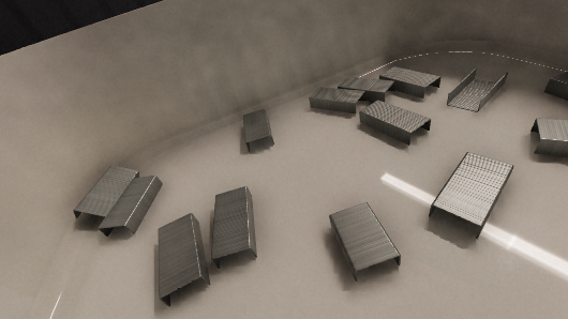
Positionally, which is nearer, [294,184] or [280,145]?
[294,184]

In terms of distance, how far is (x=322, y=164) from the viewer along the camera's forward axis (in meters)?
0.105

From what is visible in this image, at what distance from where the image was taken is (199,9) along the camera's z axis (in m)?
0.118

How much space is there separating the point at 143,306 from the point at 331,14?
0.153m

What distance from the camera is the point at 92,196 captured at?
0.360 feet

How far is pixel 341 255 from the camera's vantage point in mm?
75

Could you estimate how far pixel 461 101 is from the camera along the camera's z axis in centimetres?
11.2

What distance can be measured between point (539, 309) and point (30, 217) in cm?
15.2

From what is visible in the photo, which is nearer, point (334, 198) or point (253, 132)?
point (334, 198)

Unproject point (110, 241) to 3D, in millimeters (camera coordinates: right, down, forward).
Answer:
(-67, 32, 102)

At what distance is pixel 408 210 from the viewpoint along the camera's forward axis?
80 millimetres

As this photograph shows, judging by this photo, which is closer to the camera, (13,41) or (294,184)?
(294,184)

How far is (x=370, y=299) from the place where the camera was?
0.213 ft

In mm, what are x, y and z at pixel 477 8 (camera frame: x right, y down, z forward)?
(107, -84, 136)

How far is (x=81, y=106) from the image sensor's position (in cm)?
11.9

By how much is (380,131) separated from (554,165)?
0.055m

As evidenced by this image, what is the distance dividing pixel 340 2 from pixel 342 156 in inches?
3.51
